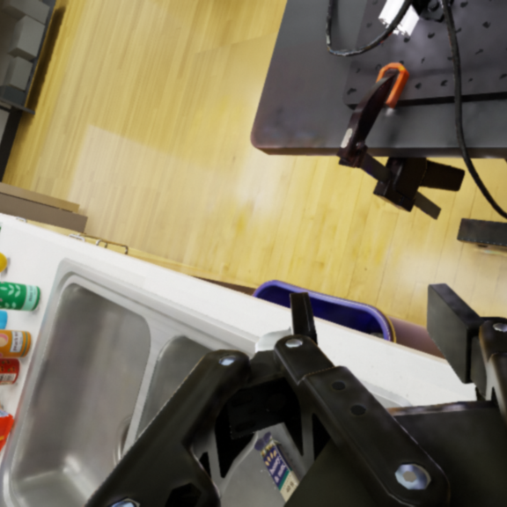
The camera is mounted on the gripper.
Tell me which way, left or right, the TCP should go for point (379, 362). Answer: right
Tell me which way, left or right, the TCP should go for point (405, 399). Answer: right
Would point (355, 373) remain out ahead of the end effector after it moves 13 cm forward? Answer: yes
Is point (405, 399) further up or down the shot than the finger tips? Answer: down
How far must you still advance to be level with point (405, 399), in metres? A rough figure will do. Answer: 0.16
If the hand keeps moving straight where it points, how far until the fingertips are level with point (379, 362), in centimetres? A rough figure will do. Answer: 20
